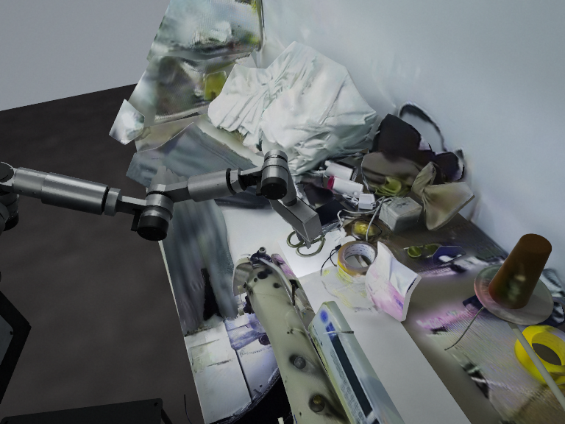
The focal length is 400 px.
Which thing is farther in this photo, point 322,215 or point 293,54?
point 293,54

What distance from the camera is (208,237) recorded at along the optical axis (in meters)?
1.195

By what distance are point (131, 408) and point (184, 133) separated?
97.1 centimetres

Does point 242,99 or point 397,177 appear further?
point 242,99

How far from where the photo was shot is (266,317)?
74.7 centimetres

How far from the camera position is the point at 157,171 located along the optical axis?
4.334 ft

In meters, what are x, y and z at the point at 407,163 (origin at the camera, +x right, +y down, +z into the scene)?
(0.381, -0.149, 1.209)

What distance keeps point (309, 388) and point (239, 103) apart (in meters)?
1.218

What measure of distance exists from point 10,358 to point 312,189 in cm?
90.4

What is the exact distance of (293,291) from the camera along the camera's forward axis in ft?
2.401

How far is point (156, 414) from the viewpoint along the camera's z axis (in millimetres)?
1226

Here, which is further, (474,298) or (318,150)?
(318,150)

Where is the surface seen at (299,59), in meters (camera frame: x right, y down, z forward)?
(0.064, -0.562, 1.457)

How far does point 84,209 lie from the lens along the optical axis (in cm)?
81.7

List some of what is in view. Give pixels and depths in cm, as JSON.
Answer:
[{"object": "tan cloth", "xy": [436, 196], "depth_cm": 113.3}, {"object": "sewing machine", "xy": [348, 402], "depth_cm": 59.9}, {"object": "small grey box", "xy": [393, 219], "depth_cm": 115.0}, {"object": "brown thread cone", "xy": [514, 269], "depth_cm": 57.4}]

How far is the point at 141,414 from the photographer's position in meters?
1.228

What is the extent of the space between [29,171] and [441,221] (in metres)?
1.025

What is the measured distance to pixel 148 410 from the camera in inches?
48.68
